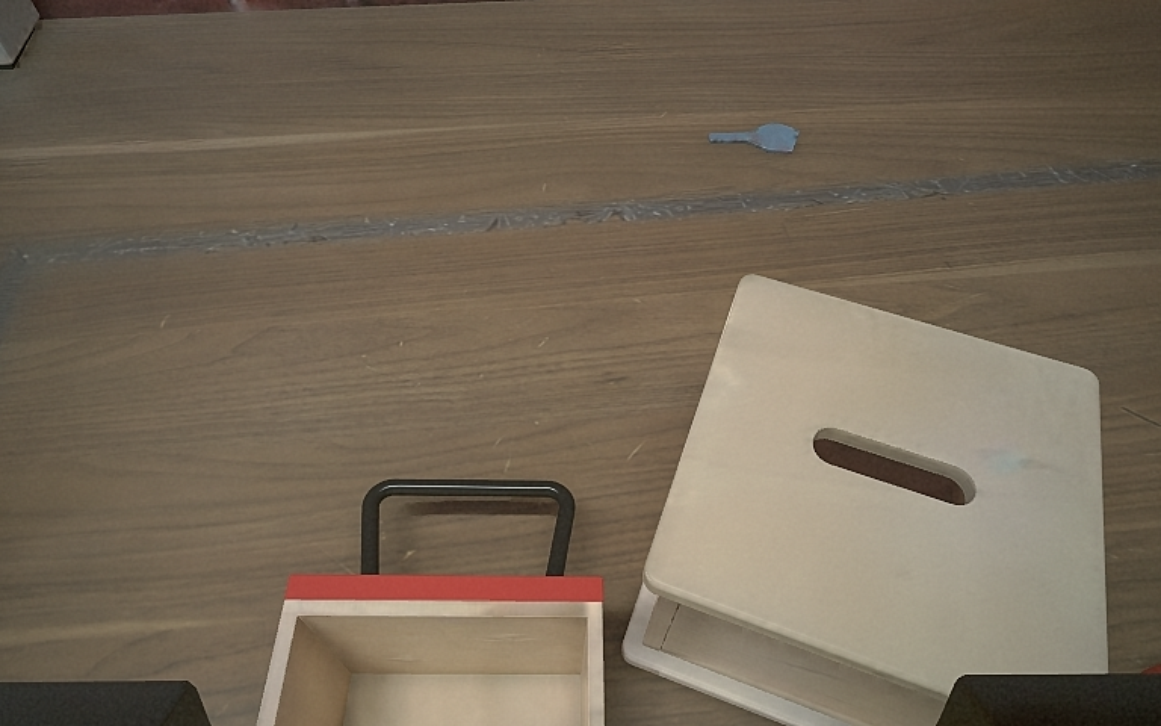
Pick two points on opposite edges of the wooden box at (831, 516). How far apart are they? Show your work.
Physical size ~ 14.9 cm
Edges: (676, 472), (1106, 595)
Size in the image = sqrt((1106 - 676)**2 + (595 - 472)**2) = 447 px
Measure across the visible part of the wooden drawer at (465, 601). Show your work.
Physical size ~ 11.3 cm
Edges: (284, 601), (603, 601)
Size in the image = 603 - 284 = 319 px
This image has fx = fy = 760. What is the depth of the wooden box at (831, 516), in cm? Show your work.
Depth = focal length * physical size / size in the image = 760 * 14.9 / 447 = 25.3 cm
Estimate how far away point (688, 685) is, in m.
0.34
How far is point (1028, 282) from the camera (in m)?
0.49
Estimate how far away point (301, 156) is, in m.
0.54
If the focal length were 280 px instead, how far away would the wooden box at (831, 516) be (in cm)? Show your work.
Depth = focal length * physical size / size in the image = 280 * 14.9 / 447 = 9.3 cm
